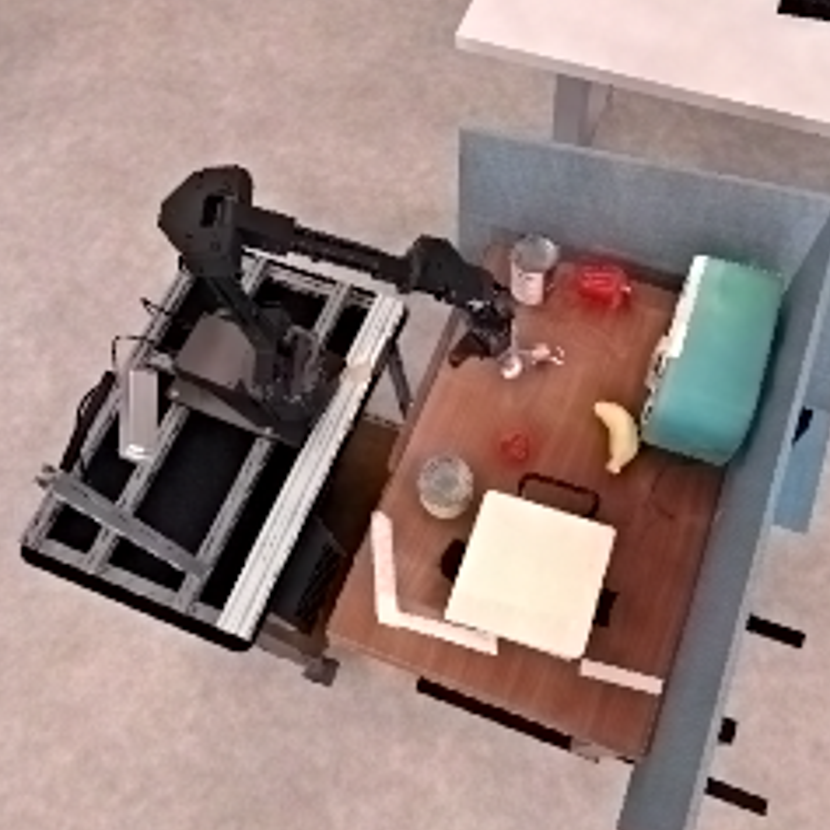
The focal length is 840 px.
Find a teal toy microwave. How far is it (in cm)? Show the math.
Pixel: (702, 337)
Edge pixels: (685, 454), (733, 263)
Apparent span = √((733 - 685)² + (454 - 263)²) = 197 px
True span ≈ 23.1 cm
Distance from the camera = focal length · true span / apparent span = 840 · 23.1 / 197 = 98.5 cm
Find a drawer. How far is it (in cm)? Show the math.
Pixel: (544, 565)
Edge pixels: (449, 547), (615, 601)
Apparent span = √((615 - 449)² + (601 - 547)²) = 175 px
True span ≈ 20.9 cm
Distance from the camera = focal length · true span / apparent span = 840 · 20.9 / 175 = 100.3 cm
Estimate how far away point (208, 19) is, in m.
2.31
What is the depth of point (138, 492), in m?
1.08
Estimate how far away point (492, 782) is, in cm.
153.5
